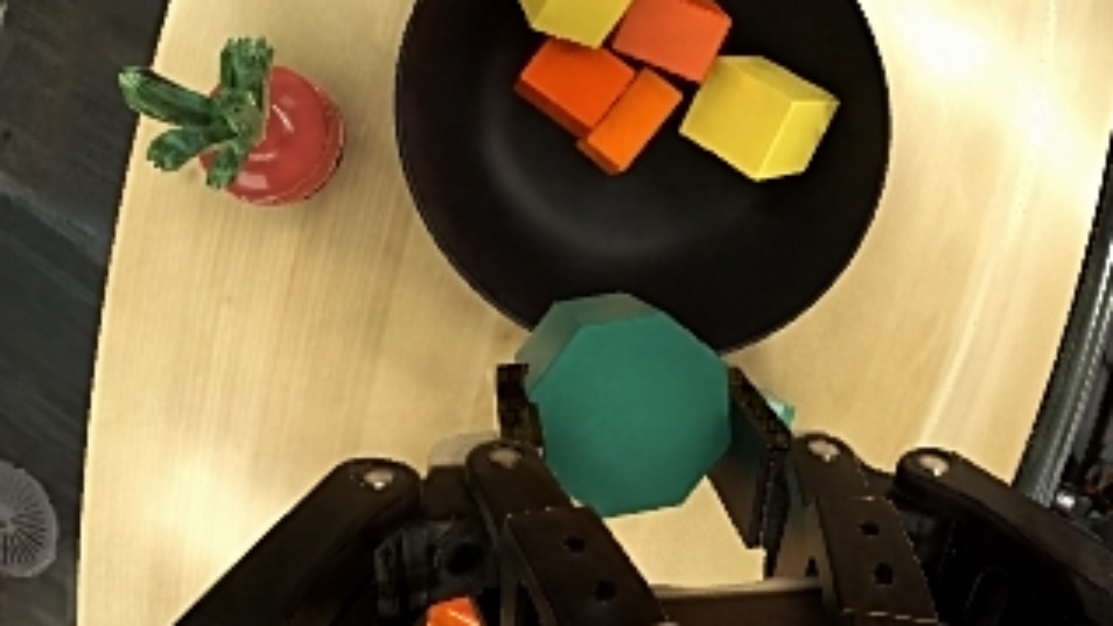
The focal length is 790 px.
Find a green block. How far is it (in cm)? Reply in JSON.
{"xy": [614, 393], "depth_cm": 14.0}
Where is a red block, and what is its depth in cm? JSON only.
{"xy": [565, 89], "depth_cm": 26.0}
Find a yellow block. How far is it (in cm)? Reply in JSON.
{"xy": [757, 127], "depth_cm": 25.6}
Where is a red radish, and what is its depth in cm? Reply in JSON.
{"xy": [278, 155], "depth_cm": 24.2}
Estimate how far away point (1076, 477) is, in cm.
52.8
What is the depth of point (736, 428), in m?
0.141
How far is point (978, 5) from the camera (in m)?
0.295
